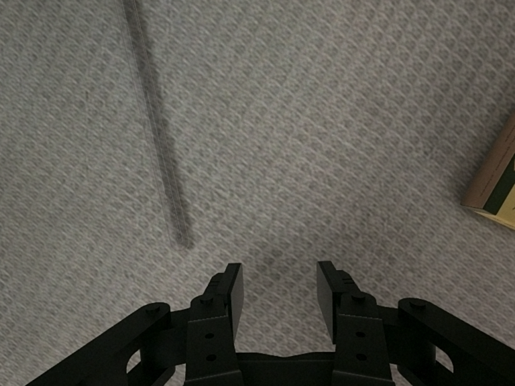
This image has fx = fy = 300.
Input: What is the depth value of the clear thin tube at pixel (144, 93)? Tell me briefly.
Output: Roughly 196 millimeters from the viewpoint.
Input: How far laterally do the gripper fingers have to travel to be aligned with the clear thin tube at pixel (144, 93)? Reply in plain English.
Output: For the clear thin tube at pixel (144, 93): 89 millimeters to the left.
Input: Please estimate how far the surface at (459, 117) lies ahead of the gripper tips along its pointing axis. Tell me briefly.
Output: Close to 73 millimeters.
Input: L/R offset to the surface at (283, 212) from the tips? Tell me briefly.
Output: Close to 4 millimeters to the right.
Input: Measure the sideways offset of the surface at (459, 117) from the jaws. Tell me briefly.
Output: Something like 123 millimeters to the right.
Input: Up-down offset from the TCP line to the clear thin tube at pixel (144, 93), per the wrist camera? Tell me briefly.
Output: 105 millimeters up in the wrist view.
